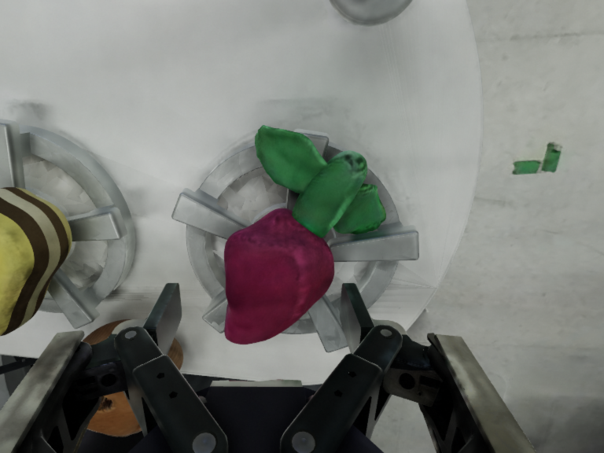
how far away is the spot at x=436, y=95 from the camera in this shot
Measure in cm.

That's 18.5 cm.

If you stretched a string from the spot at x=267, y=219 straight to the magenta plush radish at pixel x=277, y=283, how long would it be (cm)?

3.2 cm

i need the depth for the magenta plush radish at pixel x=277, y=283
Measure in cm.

Looks like 16.2 cm.

